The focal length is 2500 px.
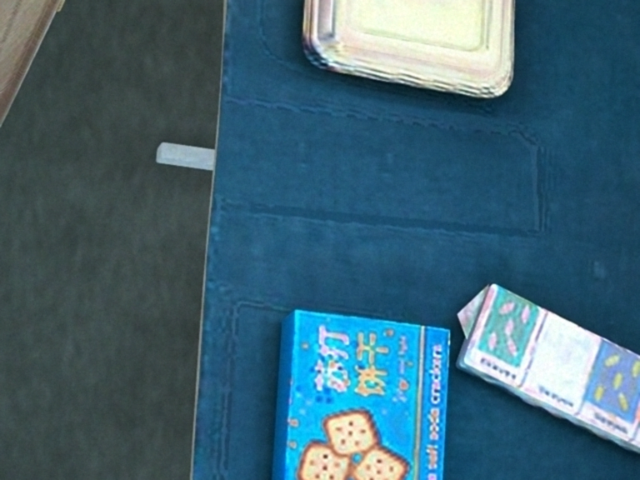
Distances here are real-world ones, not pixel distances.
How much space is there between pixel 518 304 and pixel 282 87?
11.62 inches

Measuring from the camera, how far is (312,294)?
2.267m

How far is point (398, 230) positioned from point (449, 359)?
0.419 feet

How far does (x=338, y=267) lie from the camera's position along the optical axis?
89.73 inches

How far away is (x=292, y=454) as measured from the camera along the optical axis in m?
2.177

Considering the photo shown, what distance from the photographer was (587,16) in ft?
7.860

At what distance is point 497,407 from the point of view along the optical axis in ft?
7.505

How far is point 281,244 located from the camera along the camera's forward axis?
2.270 m

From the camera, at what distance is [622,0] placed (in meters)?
2.409

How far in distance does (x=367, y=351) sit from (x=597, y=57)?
0.394m

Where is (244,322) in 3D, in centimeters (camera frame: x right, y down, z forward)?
(-6.8, 7.4, 224.6)

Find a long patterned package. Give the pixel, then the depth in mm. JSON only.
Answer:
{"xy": [500, 331], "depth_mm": 2267}

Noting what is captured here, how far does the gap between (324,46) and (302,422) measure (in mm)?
348

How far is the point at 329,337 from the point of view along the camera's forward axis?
2.208 metres

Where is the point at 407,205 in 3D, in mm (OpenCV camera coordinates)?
(80, -32, 2308)
